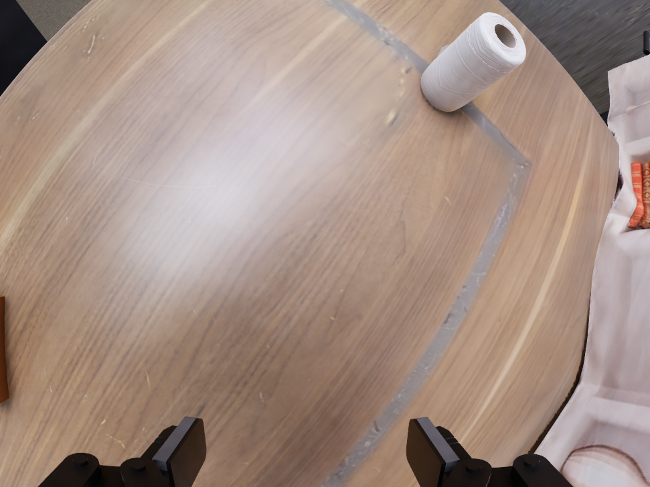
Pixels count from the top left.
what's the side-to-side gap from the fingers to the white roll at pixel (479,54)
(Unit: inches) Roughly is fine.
right 5 in

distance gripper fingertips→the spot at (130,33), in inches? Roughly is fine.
13 in

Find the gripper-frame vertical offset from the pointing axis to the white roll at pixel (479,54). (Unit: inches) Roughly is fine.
up 9 in

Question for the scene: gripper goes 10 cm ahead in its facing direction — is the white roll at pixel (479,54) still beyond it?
no

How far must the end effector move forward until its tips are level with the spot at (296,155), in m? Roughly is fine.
0.12 m

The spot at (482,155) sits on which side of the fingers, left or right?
right

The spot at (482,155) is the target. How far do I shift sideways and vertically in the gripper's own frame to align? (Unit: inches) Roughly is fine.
right 7 in, up 7 in

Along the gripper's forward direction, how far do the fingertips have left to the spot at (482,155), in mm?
154 mm

